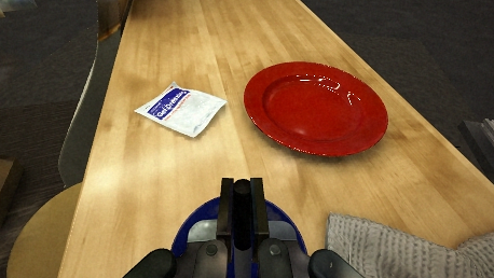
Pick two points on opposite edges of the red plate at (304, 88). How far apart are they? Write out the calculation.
Actual size ≈ 25.3 cm
Edges: (244, 91), (387, 127)
Size in pixels = √((387 - 244)² + (127 - 91)²) = 147 px
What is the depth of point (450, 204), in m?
0.348
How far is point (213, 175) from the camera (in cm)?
37.1
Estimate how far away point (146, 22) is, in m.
0.742
